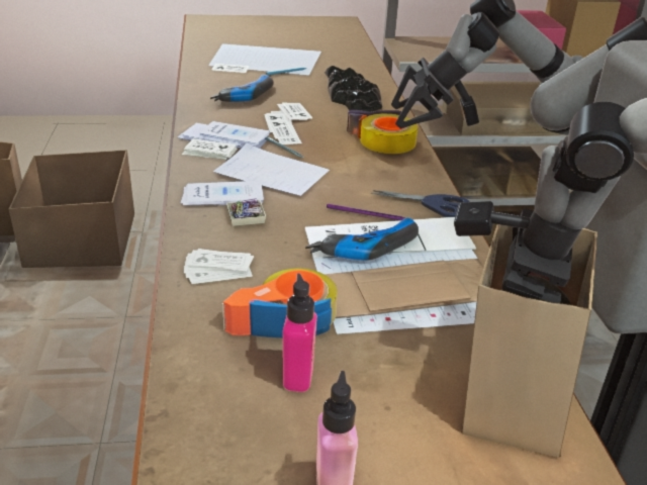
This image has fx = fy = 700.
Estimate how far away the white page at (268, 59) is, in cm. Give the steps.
Real size ~ 30.3 cm
Opposite edges: (215, 55), (315, 63)
Size in the image = sqrt((315 - 215)**2 + (63 - 55)**2) = 100 px
Depth = focal length * real size / size in the image = 700 * 30.3 / 100 = 212.1 cm
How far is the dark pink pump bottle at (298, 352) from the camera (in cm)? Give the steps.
Real size ~ 4.1 cm
Opposite edges: (283, 352), (314, 352)
Size in the image = 314 - 283 = 31 px
Depth = focal length * real size / size in the image = 700 * 4.1 / 31 = 92.6 cm
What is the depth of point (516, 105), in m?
2.443
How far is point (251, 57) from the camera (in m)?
2.131
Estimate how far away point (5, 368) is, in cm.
226.9
